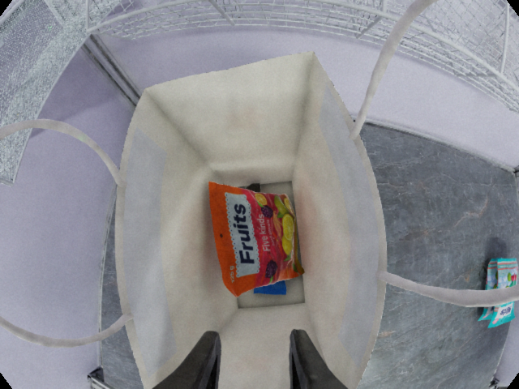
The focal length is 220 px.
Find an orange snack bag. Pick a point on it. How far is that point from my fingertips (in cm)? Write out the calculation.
Where the fingertips would meet: at (253, 343), depth ≈ 8.4 cm
Orange snack bag: at (258, 248), depth ≈ 25.2 cm
Ahead = object depth - fingertip depth = 25.2 - 8.4 = 16.8 cm
Right of the fingertips ≈ 0.1 cm
Down from the fingertips ≈ -0.5 cm
Total distance = sqrt(ahead^2 + right^2 + down^2) = sqrt(16.8^2 + 0.1^2 + (-0.5)^2) = 16.8 cm
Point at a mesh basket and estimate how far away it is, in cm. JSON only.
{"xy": [75, 53], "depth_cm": 13.4}
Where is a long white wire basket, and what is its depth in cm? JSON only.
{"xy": [361, 8], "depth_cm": 8.3}
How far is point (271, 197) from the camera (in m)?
0.306
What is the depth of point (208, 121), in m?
0.170
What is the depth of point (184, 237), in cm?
19.1
